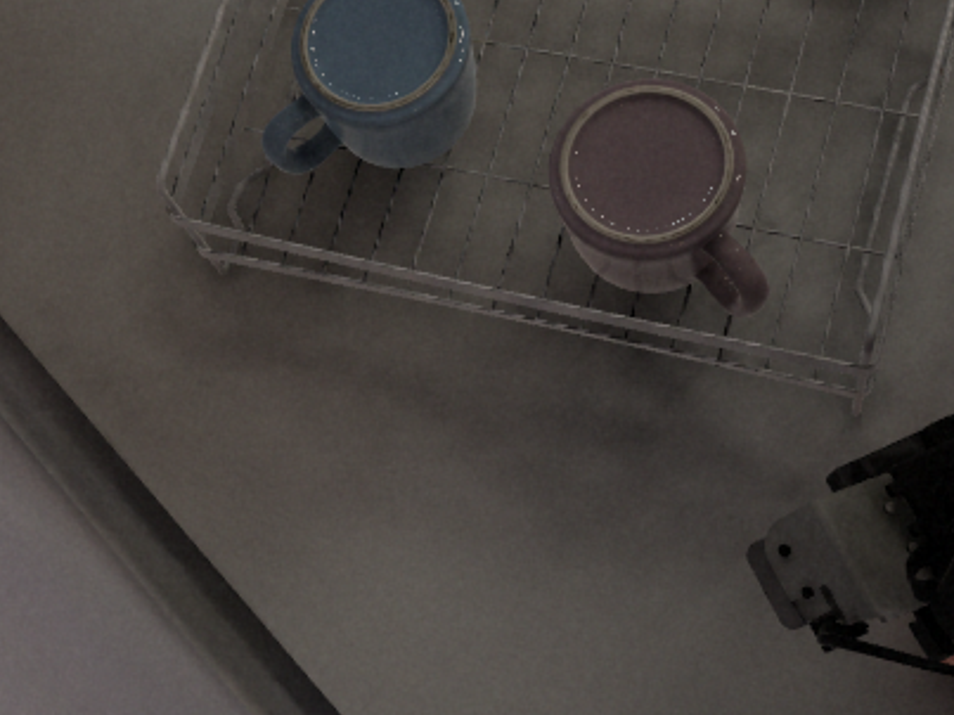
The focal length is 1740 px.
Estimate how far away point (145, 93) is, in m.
1.16
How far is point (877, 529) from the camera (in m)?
0.77
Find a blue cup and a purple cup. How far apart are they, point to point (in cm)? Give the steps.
Blue cup: pixel (375, 88), depth ≈ 97.6 cm
Purple cup: pixel (642, 147), depth ≈ 93.1 cm
Difference in the image plane ≈ 14.6 cm
Depth difference = 97.6 − 93.1 = 4.5 cm
Straight-line distance = √(difference in the image plane² + depth difference²) = √(14.6² + 4.5²) = 15.3 cm
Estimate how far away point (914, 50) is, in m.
1.05
